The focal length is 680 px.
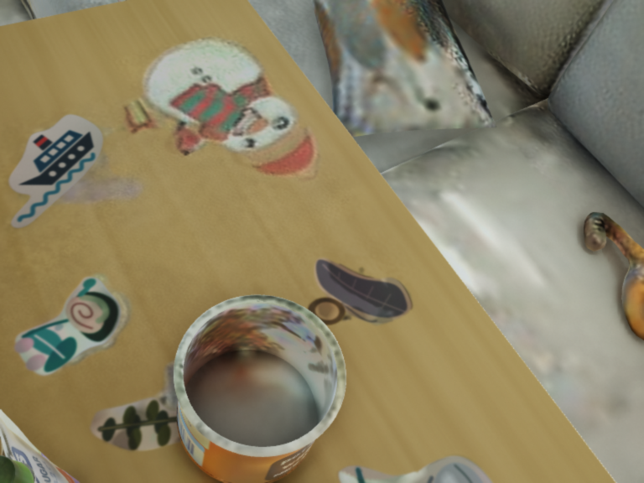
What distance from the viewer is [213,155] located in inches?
18.63

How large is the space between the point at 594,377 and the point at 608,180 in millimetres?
462

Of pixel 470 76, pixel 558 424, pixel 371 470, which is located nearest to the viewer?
pixel 371 470

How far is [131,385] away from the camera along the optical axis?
1.223 feet

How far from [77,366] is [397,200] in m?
0.237

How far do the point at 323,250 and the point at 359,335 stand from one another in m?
0.064

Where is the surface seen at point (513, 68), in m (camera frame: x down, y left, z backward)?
(-0.371, -0.410, -1.461)

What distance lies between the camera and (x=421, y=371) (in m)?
0.412

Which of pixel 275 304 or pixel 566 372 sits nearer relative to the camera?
pixel 275 304

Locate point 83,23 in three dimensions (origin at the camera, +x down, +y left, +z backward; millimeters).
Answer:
(-166, 182, -520)

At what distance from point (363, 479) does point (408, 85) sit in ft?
3.133

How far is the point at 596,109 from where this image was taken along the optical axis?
1.330m

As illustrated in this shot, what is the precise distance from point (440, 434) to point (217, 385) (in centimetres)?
13.1

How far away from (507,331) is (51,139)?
2.587ft

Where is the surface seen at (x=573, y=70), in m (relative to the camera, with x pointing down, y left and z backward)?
(-0.337, -0.496, -1.343)

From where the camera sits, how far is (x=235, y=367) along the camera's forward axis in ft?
1.276

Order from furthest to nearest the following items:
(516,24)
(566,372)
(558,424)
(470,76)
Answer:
(516,24)
(470,76)
(566,372)
(558,424)

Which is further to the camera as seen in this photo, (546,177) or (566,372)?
(546,177)

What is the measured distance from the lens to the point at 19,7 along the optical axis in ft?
4.546

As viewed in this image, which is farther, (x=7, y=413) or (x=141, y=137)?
(x=141, y=137)

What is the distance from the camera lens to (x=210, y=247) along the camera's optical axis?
0.431 meters

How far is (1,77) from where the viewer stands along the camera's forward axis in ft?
1.558

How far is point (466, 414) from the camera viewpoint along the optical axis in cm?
40.2
